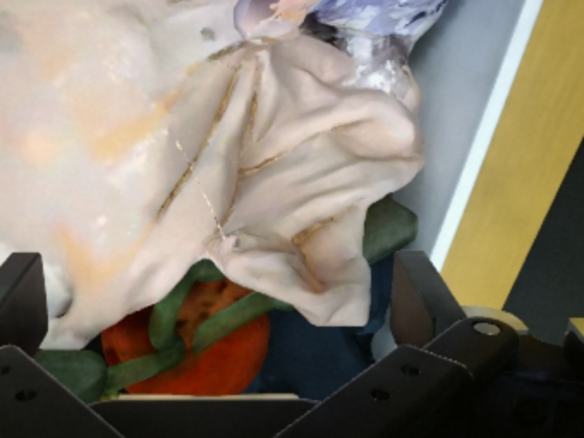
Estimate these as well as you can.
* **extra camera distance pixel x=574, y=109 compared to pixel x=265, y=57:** 16.5 cm
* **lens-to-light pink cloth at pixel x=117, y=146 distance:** 23.5 cm
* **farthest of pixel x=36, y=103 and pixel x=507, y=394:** pixel x=36, y=103
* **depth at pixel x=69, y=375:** 23.8 cm
